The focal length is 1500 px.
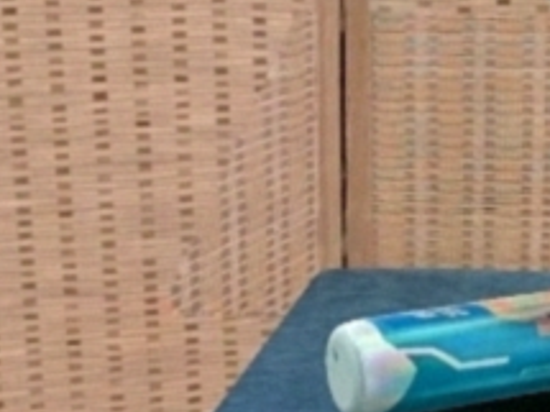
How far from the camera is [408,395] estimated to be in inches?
25.64

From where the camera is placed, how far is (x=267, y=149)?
1.596m

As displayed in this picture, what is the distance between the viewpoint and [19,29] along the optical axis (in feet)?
5.003

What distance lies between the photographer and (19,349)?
1.592 meters

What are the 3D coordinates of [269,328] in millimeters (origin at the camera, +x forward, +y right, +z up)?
(1638, -5, -133)

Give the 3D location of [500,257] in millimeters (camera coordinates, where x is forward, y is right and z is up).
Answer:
(1619, 244, -55)

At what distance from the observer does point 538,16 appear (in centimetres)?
155.9

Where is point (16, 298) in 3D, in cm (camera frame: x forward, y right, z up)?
(158.0, -26.3, -9.6)

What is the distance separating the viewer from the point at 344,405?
662 millimetres

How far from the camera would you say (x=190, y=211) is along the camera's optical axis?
1.595 m

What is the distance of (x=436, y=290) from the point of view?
3.885 feet

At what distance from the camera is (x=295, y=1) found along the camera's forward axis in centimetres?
156.9
